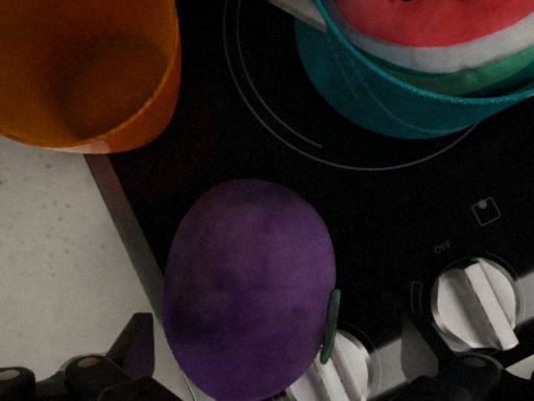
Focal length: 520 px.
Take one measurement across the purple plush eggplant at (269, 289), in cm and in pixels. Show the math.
Physical span ≈ 6.8 cm
Endpoints: (162, 289), (338, 289)
Span in the image = 338 − 162 = 176 px
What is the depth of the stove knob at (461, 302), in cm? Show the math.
Physical span ≈ 4.2 cm
Endpoints: (428, 302), (520, 304)
Span in the image = √((520 − 428)² + (304 − 302)²) = 92 px
Depth = focal length × physical span / span in the image = 520 × 4.2 / 92 = 23.7 cm
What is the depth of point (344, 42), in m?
0.169
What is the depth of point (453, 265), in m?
0.236
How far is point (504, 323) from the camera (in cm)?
22.1
